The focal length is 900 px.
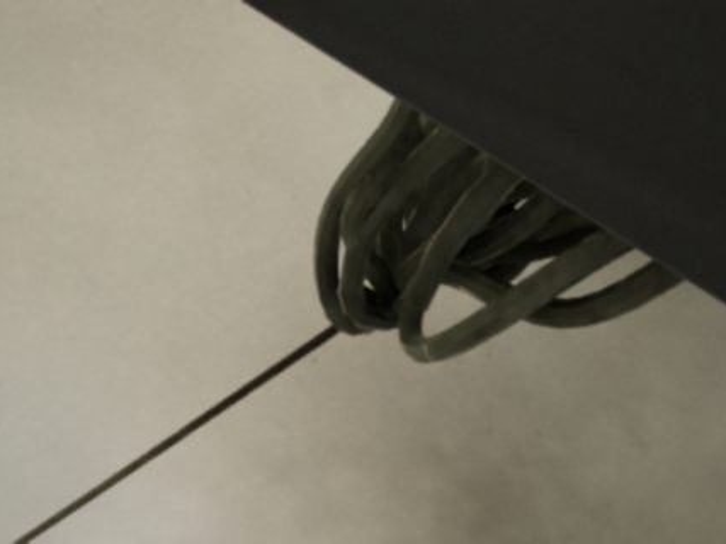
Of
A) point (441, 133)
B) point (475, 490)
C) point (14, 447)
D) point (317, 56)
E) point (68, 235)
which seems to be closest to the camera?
point (441, 133)

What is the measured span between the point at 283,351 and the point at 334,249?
0.715 metres

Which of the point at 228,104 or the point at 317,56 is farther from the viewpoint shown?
the point at 317,56

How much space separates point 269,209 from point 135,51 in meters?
0.274

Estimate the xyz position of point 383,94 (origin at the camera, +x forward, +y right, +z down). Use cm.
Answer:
(109.3, 2.5, -21.7)

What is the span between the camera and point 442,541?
79.8 cm

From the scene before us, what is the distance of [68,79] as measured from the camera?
3.336ft

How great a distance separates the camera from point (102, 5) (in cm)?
109.1

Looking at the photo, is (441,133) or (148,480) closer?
(441,133)

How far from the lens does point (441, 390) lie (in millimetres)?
882

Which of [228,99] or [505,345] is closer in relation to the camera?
[505,345]

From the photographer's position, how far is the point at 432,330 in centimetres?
91.8

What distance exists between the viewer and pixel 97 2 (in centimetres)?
109.2

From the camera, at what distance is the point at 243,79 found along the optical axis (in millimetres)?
1065

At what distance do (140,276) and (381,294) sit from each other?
0.751 meters

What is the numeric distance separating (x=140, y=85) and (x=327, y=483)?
0.515 m

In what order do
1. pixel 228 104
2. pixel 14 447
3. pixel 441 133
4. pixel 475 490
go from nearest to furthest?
pixel 441 133 < pixel 14 447 < pixel 475 490 < pixel 228 104

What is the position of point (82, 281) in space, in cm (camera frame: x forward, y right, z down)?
(87.7, -27.6, 0.9)

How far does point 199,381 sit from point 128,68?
1.356 ft

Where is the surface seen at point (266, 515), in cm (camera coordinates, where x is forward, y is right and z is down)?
(78.2, -8.5, 21.4)

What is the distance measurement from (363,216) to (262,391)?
70.8 cm

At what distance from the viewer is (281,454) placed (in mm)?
816

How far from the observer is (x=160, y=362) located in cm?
84.4
